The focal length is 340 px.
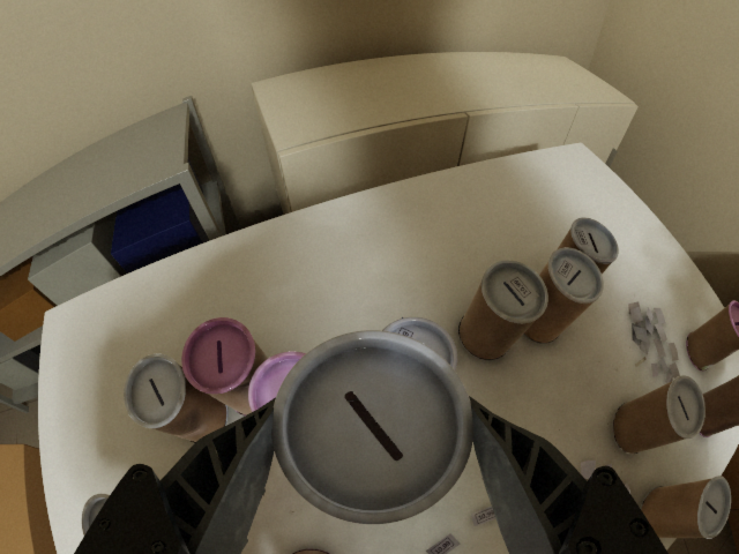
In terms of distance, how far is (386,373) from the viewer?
12.6 centimetres

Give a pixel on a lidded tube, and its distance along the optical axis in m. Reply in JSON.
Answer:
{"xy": [485, 335], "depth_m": 0.334}

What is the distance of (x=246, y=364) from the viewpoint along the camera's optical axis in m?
0.270

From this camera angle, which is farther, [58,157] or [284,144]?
[58,157]

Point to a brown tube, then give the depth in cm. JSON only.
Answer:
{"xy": [672, 501], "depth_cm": 20.4}

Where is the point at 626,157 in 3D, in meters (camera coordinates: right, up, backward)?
(1.360, 0.633, -1.331)

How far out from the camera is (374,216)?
19.85 inches

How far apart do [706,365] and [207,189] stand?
1.380 metres

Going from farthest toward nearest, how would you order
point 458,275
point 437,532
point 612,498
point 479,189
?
point 479,189 > point 458,275 > point 437,532 > point 612,498

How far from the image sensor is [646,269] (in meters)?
0.451

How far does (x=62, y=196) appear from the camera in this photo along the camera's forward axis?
0.595 meters

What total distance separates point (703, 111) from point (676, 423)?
60.70 inches

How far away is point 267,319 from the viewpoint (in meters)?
0.408

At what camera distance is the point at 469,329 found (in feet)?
1.177

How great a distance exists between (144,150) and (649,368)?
1111 millimetres

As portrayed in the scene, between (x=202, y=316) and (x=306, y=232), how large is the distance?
19.3 cm

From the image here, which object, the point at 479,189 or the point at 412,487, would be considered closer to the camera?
the point at 412,487

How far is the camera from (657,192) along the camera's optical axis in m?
1.218

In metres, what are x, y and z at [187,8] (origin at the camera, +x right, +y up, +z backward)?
(-0.496, 0.732, -0.610)
